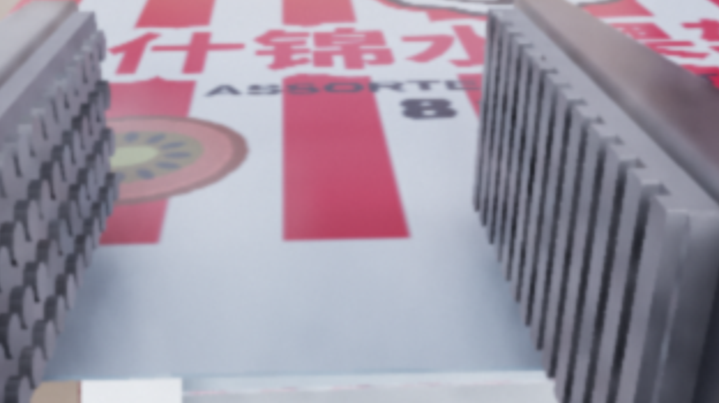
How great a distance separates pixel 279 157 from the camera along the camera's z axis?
0.129m

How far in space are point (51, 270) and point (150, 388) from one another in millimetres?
189

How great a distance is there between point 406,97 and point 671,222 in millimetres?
99

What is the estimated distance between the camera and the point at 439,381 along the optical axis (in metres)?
0.320

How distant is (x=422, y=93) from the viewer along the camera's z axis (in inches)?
5.97

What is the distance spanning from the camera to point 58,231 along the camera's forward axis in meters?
0.077

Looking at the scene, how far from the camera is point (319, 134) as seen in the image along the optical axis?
13.6 centimetres

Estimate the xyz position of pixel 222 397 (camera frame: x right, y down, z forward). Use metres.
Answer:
(-0.056, 0.080, 0.382)

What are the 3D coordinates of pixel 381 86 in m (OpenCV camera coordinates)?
(0.003, -0.018, 0.154)

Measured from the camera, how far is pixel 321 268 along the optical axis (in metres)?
0.102

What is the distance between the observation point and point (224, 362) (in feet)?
0.284

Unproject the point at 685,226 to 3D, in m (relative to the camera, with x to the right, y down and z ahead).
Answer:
(0.017, 0.001, 0.053)

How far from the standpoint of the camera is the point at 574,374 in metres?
0.069

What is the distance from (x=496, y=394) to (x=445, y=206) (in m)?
0.288

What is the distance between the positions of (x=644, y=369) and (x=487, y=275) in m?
0.045

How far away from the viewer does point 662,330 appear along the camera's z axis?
55 millimetres
